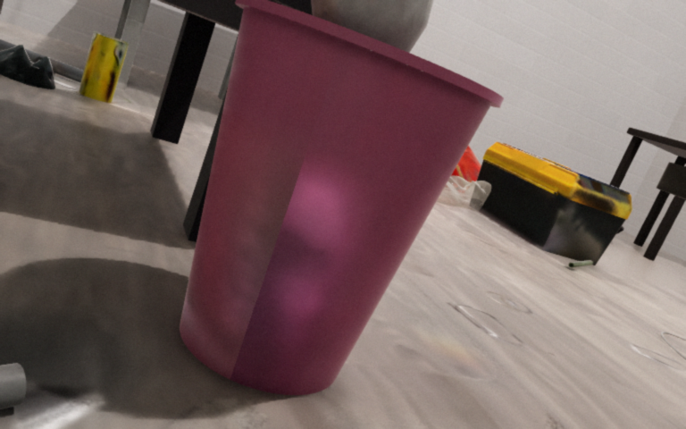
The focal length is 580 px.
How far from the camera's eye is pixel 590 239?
1429mm

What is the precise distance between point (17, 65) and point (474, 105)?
97.4cm

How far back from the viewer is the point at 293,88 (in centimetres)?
33.2

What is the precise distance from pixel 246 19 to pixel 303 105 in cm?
7.5

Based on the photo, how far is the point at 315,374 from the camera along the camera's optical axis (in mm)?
403

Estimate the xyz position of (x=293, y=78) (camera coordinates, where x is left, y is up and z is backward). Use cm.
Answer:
(2.8, 7.7, -33.1)

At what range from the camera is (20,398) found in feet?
0.951

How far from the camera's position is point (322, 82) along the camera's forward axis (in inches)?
12.81

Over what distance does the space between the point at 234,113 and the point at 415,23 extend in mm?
124

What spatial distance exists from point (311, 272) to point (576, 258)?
1238mm

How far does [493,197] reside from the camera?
62.23 inches

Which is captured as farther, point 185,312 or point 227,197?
point 185,312

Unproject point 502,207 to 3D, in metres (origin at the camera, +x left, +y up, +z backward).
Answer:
(-0.421, 0.018, -1.542)

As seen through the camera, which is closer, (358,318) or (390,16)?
(390,16)

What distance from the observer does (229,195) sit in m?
0.370

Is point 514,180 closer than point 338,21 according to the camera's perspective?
No

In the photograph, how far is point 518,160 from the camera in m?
1.518
